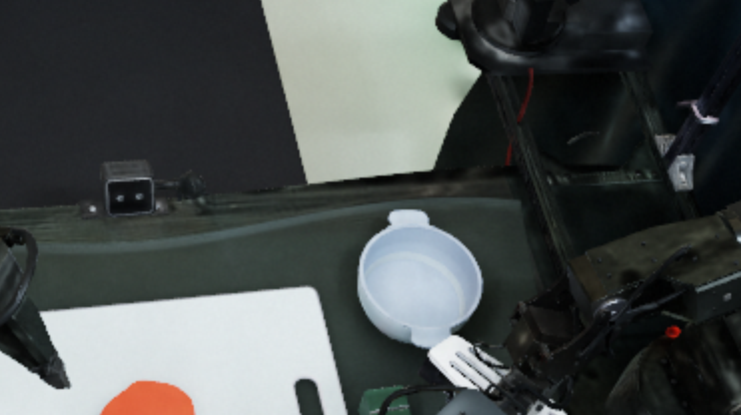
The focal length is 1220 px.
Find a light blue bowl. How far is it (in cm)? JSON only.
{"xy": [408, 264], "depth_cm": 123.3}
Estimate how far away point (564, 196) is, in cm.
133.6
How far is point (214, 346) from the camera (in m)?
1.129
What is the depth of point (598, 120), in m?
1.630
